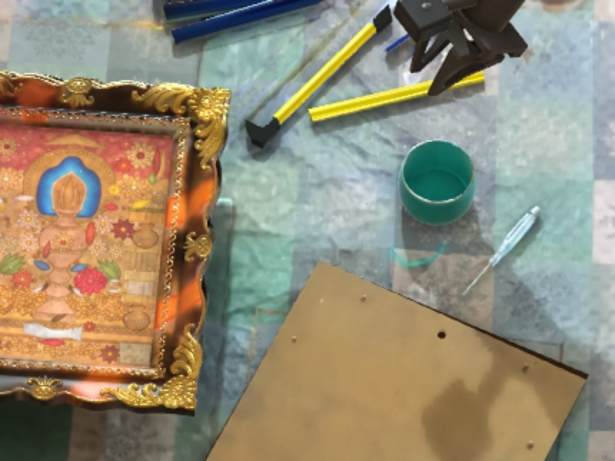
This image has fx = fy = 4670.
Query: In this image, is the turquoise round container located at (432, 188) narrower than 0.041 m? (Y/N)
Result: N
